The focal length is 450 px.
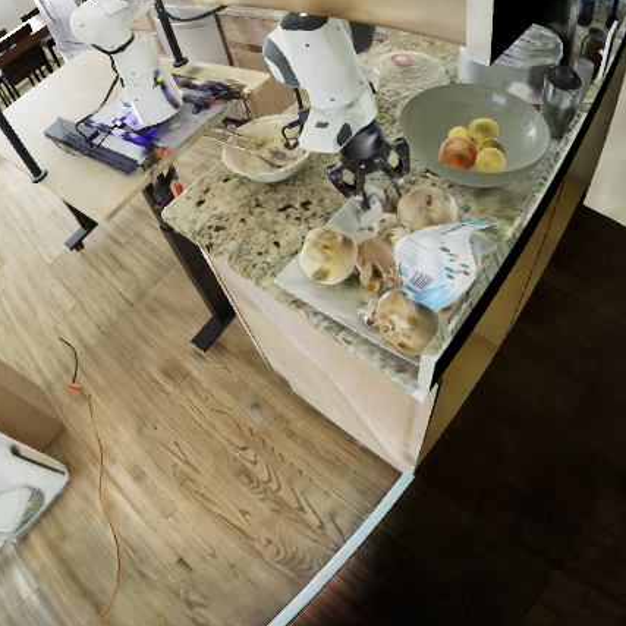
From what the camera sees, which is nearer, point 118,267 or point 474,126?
point 474,126

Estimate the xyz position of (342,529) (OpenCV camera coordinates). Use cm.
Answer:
(9.9, 71.0, 134.4)

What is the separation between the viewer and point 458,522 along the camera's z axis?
50.89 inches

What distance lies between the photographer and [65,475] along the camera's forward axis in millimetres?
1526

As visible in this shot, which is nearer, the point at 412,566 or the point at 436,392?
the point at 436,392

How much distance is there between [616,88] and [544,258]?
29.91 inches

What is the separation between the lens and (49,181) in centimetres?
112.3

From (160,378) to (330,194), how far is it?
1.215 meters

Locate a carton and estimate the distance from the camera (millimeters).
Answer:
(16,406), 1429 millimeters

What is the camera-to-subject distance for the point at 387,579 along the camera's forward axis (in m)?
1.235

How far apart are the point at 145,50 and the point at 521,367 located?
1.577m

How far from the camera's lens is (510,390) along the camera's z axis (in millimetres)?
1487

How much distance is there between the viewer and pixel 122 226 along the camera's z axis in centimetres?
225.6

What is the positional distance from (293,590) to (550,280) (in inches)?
59.70

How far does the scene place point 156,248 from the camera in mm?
2121

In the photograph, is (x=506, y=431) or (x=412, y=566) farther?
(x=506, y=431)

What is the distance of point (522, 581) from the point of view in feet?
3.763

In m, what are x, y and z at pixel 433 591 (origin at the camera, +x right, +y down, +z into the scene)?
(0.380, 0.881, 1.190)

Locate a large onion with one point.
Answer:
(337,257)
